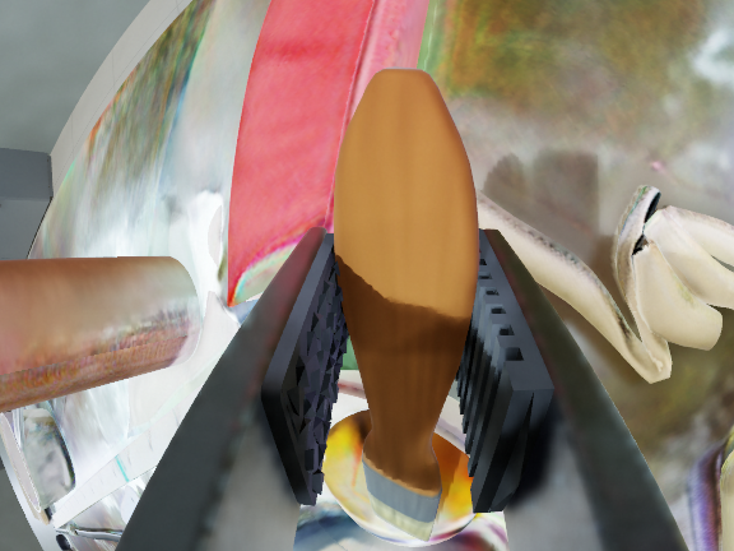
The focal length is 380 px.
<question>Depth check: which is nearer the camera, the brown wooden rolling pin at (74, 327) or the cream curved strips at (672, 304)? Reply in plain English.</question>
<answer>In this photo, of the brown wooden rolling pin at (74, 327) and the cream curved strips at (672, 304), the one closer to the camera is the cream curved strips.</answer>
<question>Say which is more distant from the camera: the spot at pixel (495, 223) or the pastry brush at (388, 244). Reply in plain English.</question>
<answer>From the camera's viewpoint, the farther of the spot at pixel (495, 223) and the pastry brush at (388, 244) is the spot at pixel (495, 223).</answer>
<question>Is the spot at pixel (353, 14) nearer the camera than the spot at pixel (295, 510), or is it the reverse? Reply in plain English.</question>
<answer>In the depth comparison of the spot at pixel (353, 14) and the spot at pixel (295, 510), the closer one is the spot at pixel (295, 510).</answer>
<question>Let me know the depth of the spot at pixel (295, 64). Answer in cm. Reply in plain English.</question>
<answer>From the viewpoint of this photo, the spot at pixel (295, 64) is 15.8 cm away.</answer>
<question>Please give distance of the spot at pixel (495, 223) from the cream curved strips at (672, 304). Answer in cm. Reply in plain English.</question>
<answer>Straight-line distance, the spot at pixel (495, 223) to the cream curved strips at (672, 304): 8.1 cm.</answer>
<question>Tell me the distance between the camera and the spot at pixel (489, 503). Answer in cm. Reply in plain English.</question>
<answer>In camera coordinates, the spot at pixel (489, 503) has a depth of 4.0 cm.</answer>
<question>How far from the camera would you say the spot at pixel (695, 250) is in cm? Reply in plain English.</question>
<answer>The range from the camera to the spot at pixel (695, 250) is 11.4 cm.</answer>
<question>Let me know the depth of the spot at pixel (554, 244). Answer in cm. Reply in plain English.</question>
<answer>The camera sees the spot at pixel (554, 244) at a depth of 14.4 cm.</answer>
